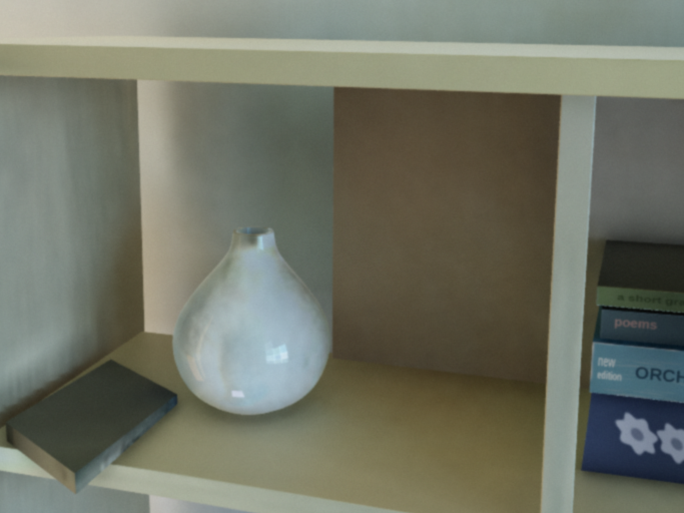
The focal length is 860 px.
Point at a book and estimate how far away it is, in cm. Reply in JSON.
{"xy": [648, 269], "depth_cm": 57.3}
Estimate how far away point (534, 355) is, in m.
0.686
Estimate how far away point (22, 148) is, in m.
0.609
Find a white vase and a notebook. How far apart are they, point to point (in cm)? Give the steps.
White vase: at (258, 312), depth ~ 59.6 cm
Notebook: at (66, 449), depth ~ 54.5 cm
Difference across the image ~ 14.0 cm
Depth difference = 59.6 - 54.5 = 5.1 cm
Distance = sqrt(difference across the image**2 + depth difference**2) = sqrt(14.0**2 + 5.1**2) = 14.9 cm
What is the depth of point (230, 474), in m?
0.543
